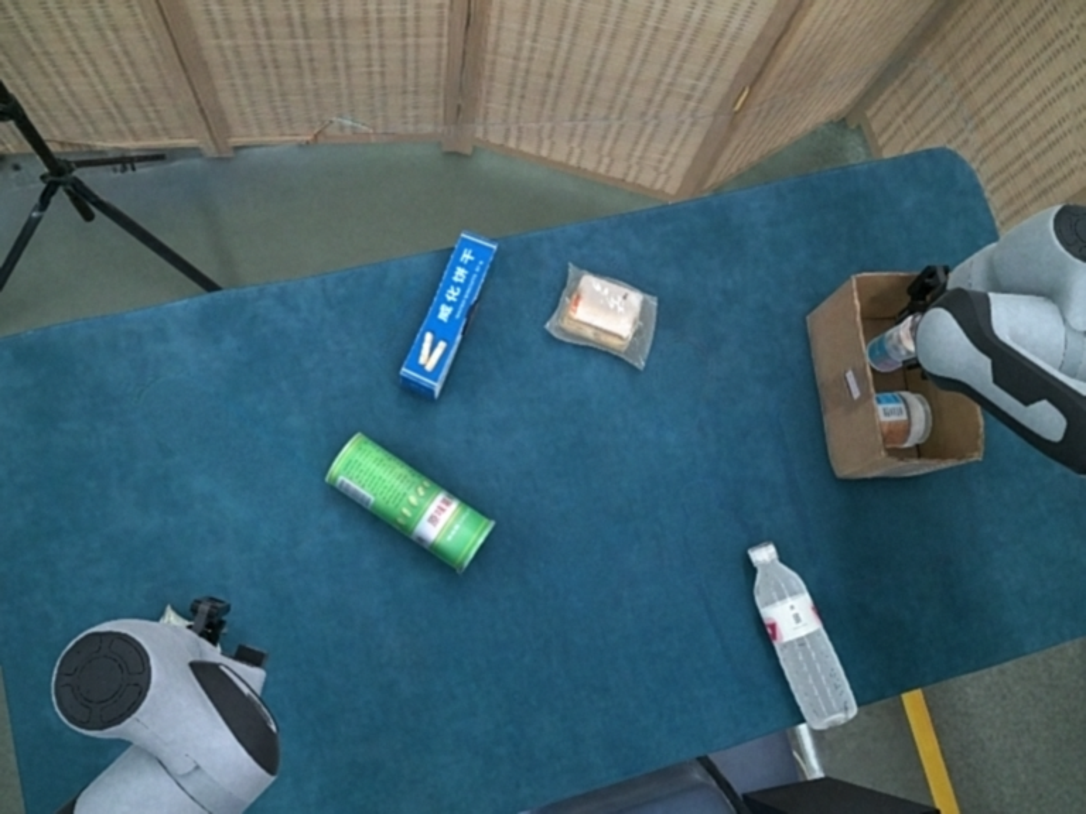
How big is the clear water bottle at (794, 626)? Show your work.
Actual size ≈ 20.1 cm
Edges: (767, 562), (837, 725)
Size in pixels = sqrt((837 - 767)^2 + (725 - 562)^2) = 177 px
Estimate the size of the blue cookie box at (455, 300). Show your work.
Actual size ≈ 21.1 cm
Edges: (416, 391), (483, 239)
Size in pixels = sqrt((483 - 416)^2 + (391 - 239)^2) = 166 px
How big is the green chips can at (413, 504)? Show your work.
Actual size ≈ 18.6 cm
Edges: (339, 454), (473, 545)
Size in pixels = sqrt((473 - 339)^2 + (545 - 454)^2) = 162 px
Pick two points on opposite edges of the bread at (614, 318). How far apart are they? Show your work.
Actual size ≈ 12.7 cm
Edges: (560, 298), (653, 333)
Size in pixels = sqrt((653 - 560)^2 + (333 - 298)^2) = 99 px
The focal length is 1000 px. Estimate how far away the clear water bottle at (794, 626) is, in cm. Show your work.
Depth = focal length * actual size / size in pixels = 1000 * 20.1 / 177 = 113.6 cm
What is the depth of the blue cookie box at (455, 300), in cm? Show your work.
Depth = focal length * actual size / size in pixels = 1000 * 21.1 / 166 = 127.1 cm
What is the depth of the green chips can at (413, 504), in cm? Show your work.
Depth = focal length * actual size / size in pixels = 1000 * 18.6 / 162 = 114.8 cm
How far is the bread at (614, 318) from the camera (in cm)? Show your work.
Depth = focal length * actual size / size in pixels = 1000 * 12.7 / 99 = 128.3 cm
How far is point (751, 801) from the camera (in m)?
1.480
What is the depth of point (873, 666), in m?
1.246
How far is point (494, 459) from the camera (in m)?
1.247
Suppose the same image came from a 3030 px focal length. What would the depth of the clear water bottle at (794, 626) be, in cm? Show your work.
Depth = focal length * actual size / size in pixels = 3030 * 20.1 / 177 = 344.1 cm
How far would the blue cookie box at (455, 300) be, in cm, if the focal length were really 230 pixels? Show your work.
Depth = focal length * actual size / size in pixels = 230 * 21.1 / 166 = 29.2 cm
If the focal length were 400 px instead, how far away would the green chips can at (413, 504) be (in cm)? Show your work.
Depth = focal length * actual size / size in pixels = 400 * 18.6 / 162 = 45.9 cm
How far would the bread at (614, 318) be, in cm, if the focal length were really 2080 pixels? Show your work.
Depth = focal length * actual size / size in pixels = 2080 * 12.7 / 99 = 266.8 cm
